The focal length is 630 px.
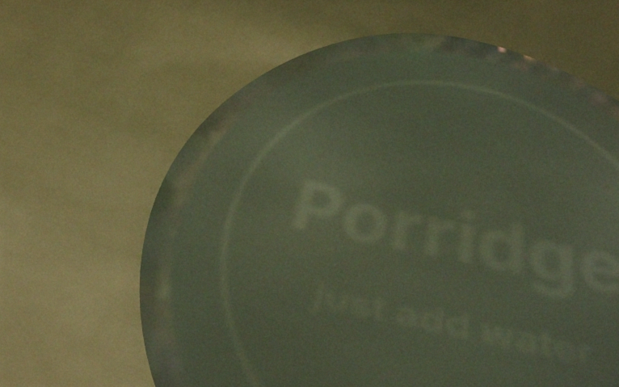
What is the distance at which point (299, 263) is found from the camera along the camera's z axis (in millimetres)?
92

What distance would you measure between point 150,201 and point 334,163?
0.340 ft

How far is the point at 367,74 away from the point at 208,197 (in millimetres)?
37

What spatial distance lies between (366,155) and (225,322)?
1.40 inches

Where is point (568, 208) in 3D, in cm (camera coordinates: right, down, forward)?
(4.1, 0.2, 10.0)

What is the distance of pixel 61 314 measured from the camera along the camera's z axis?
171mm

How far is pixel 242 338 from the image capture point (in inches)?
3.37

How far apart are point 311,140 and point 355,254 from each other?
0.85 inches

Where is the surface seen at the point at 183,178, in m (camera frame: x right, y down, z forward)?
(-0.020, -0.002, 0.098)

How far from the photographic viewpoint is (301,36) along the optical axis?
0.757 ft

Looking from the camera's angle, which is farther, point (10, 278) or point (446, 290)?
point (10, 278)

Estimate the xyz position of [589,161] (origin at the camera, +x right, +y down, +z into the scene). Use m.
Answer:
(0.047, -0.005, 0.105)

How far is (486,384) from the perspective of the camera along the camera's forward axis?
0.277 feet

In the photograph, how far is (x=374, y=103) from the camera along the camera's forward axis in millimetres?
109

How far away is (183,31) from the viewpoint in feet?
0.748

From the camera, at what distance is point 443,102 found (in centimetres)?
11.0

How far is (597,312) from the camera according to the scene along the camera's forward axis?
91mm

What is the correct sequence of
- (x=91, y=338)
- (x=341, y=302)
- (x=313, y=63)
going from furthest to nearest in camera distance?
(x=91, y=338) → (x=313, y=63) → (x=341, y=302)

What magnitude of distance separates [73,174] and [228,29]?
0.256 ft

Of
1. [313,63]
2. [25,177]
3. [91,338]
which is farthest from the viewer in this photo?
[25,177]

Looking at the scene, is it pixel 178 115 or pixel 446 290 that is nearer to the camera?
pixel 446 290

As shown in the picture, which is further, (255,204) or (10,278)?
(10,278)
